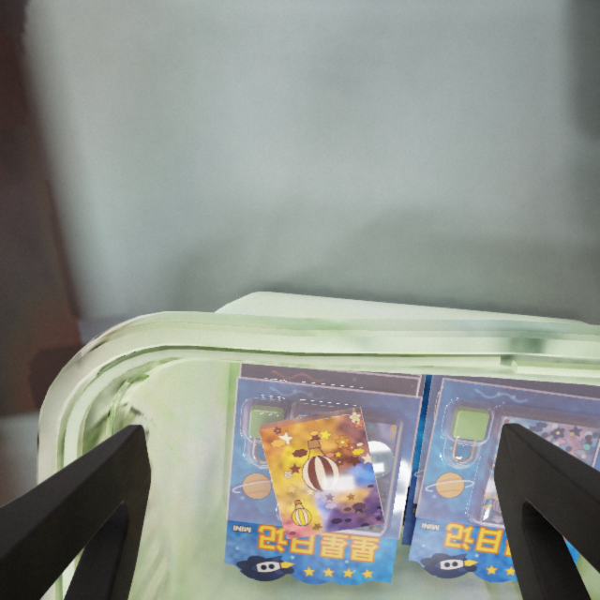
Would the tool's pointing direction hit within 0.045 meters of the spot at pixel x=305, y=343? (Y/N)
Answer: Y.
From fingertips to the small patterned square at x=324, y=485, what's the distance? Answer in meters.
Answer: 0.198 meters, roughly.
In the eye-in-hand camera, how far vertically is the spot at pixel x=124, y=100 from the gripper's approach line? Answer in meters.
Answer: About 0.026 meters up.
How much left-right adjustment before the fingers are lined up with the spot at pixel x=186, y=306? Answer in meters.
Answer: Should be 0.081 meters to the left.
What side-to-side motion aligns the claw with the spot at pixel x=124, y=100? Answer in meters.
Answer: About 0.113 meters to the left, I think.
How far must the end effector move forward until its tips are level with the spot at pixel x=305, y=343? Answer in meters.
Answer: Around 0.070 meters to go.
